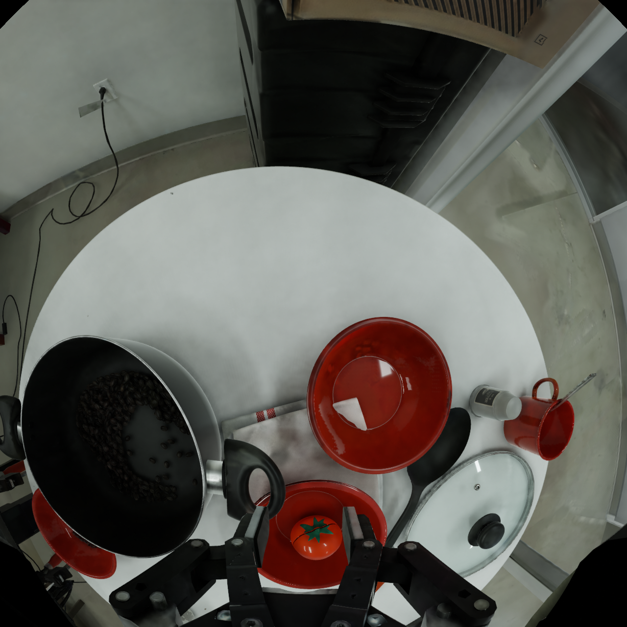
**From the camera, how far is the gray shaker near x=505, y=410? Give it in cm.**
27.7

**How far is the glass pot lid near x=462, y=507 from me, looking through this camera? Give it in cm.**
30.1

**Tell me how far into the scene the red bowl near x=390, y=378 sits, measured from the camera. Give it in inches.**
13.2

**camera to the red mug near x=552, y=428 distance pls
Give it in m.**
0.309

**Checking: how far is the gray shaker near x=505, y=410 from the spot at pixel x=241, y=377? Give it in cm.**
31.5

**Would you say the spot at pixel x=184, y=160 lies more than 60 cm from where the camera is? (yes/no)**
Yes.

